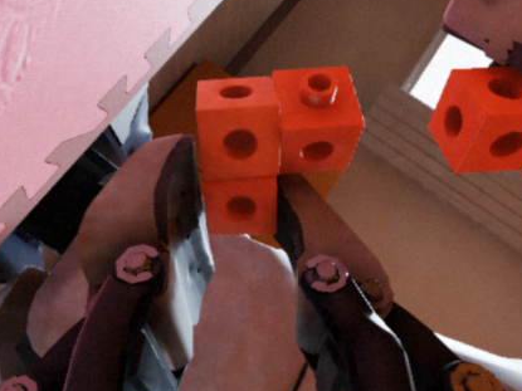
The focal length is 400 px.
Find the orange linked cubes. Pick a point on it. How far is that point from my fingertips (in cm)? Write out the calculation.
Where the fingertips would meet: pixel (239, 165), depth ≈ 13.0 cm
Orange linked cubes: pixel (239, 118), depth ≈ 9.4 cm
Forward = object depth - fingertip depth = 9.4 - 13.0 = -3.6 cm
Right of the fingertips ≈ 0.0 cm
Down from the fingertips ≈ -1.0 cm
Straight-line distance = sqrt(forward^2 + right^2 + down^2) = sqrt((-3.6)^2 + 0.0^2 + (-1.0)^2) = 3.7 cm
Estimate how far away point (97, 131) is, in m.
0.28
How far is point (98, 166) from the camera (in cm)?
65.2
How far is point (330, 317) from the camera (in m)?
0.08
